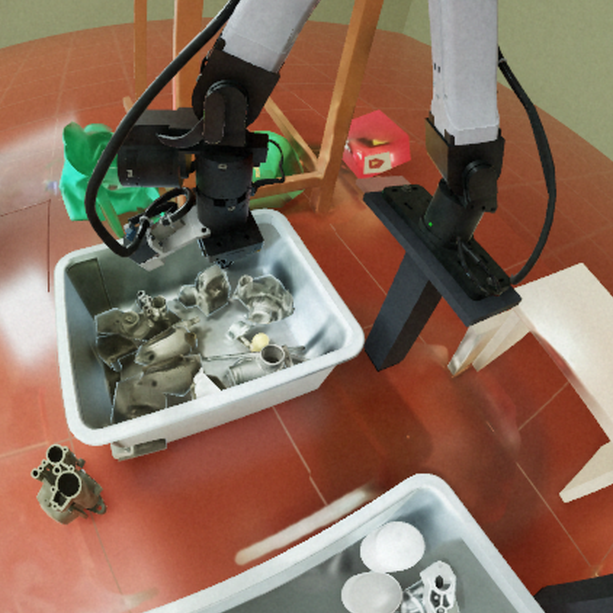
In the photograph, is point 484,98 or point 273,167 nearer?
point 484,98

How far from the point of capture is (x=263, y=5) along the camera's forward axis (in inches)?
8.53

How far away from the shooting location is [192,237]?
389mm

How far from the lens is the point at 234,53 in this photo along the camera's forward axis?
23.9 cm

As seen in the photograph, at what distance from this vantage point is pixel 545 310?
1.538 ft

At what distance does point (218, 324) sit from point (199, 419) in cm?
20.2

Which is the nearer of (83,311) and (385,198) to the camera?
(385,198)

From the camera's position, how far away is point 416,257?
0.43 meters

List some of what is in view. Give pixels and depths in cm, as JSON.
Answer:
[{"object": "red box", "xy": [371, 151], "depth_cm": 91.6}]

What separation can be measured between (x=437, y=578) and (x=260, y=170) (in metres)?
0.77

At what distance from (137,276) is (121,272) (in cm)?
2.9

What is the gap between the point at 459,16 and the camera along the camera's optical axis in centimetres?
22.7

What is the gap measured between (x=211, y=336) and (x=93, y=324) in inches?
7.86

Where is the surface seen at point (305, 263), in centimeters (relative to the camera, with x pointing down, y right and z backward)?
(-6.3, -0.1, -56.5)

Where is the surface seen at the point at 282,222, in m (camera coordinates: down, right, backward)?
(-0.135, -0.039, -0.613)

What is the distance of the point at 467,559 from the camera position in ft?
1.14

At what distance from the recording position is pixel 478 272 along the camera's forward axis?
0.40 metres

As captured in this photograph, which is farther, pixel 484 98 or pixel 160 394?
pixel 160 394
